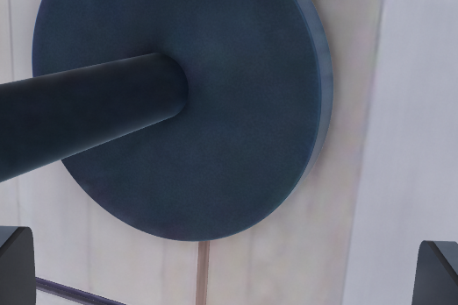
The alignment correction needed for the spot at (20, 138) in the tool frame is 13.5 centimeters to the left and 3.5 centimeters down.
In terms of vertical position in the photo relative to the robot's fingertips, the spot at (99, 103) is further up.
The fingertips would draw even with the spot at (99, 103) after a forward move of 34.3 centimeters.
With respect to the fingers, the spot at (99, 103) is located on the left.
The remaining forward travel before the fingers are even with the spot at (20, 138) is 26.3 centimeters.
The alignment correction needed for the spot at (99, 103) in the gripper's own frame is 10.2 centimeters to the left and 2.8 centimeters down.
